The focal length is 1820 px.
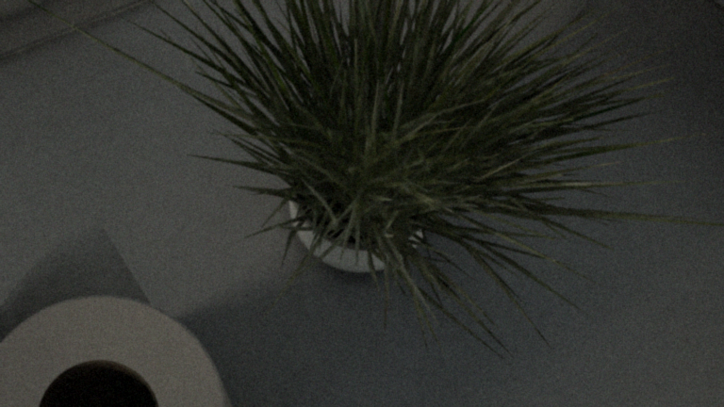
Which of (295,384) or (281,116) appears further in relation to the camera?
(295,384)

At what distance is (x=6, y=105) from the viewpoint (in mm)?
934

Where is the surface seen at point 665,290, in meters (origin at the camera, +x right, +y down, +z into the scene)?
(0.154, 0.044, 0.925)

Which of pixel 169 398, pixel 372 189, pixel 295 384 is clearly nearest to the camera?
pixel 169 398

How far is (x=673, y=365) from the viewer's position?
3.011ft

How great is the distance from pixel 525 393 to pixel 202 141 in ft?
0.685

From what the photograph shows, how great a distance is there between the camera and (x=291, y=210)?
88.8 centimetres

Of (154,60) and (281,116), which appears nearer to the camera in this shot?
(281,116)

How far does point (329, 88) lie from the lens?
2.557 ft

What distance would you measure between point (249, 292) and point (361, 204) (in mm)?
148

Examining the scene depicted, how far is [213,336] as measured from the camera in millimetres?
913

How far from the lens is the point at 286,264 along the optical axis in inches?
36.30

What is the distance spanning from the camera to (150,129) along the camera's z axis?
934 mm

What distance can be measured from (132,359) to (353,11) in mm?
224

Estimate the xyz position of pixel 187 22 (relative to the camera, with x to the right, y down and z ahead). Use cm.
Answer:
(-9.1, -9.5, 94.6)

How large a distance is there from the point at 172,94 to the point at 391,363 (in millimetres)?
179

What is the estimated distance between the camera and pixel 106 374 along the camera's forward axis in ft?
2.180
